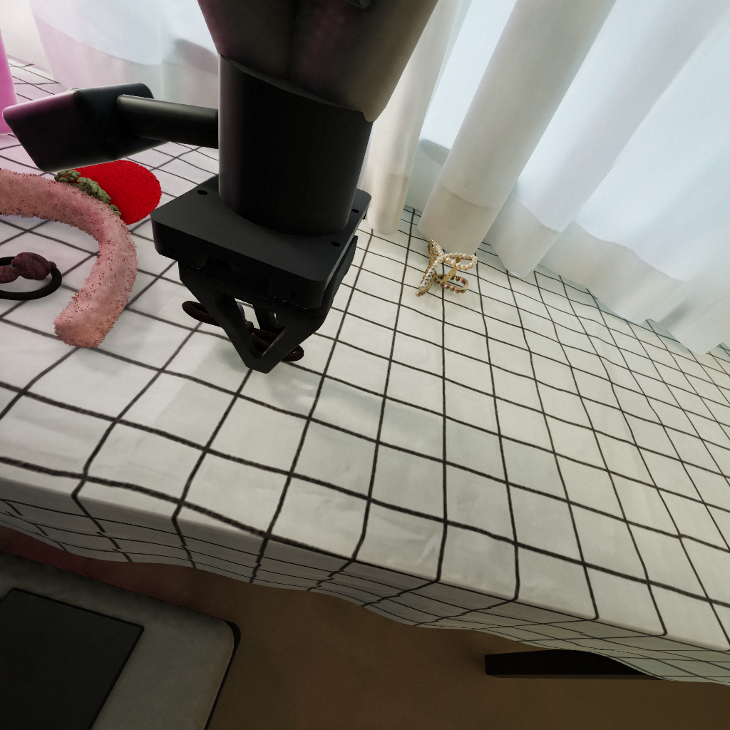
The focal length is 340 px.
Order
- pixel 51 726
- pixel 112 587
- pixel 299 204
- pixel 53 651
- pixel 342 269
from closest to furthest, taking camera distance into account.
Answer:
pixel 299 204
pixel 342 269
pixel 51 726
pixel 53 651
pixel 112 587

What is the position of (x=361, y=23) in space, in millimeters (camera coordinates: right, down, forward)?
(-1, -91, 90)

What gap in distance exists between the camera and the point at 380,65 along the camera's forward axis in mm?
100

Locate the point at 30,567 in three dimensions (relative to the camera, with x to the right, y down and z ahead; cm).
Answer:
(-52.5, 31.7, 53.3)

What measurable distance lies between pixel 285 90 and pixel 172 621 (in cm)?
70.9

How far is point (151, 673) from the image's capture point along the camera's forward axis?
0.49m

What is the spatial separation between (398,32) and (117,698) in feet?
2.45

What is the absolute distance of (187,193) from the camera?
133 millimetres

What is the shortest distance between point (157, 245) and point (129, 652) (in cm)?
64.8

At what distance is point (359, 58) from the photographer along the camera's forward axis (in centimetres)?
9.8

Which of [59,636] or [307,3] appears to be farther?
[59,636]

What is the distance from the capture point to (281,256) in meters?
0.12

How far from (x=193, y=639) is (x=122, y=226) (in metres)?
0.60

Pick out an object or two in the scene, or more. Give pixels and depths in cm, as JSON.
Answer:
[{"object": "hair tie", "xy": [30, 265], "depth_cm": 20.6}, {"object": "pink headband", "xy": [113, 194], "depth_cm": 25.1}]

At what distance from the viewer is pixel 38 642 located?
47.1 cm

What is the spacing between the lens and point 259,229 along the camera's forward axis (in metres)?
0.13

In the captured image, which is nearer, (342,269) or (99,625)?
(342,269)

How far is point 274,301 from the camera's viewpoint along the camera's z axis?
14.9 cm
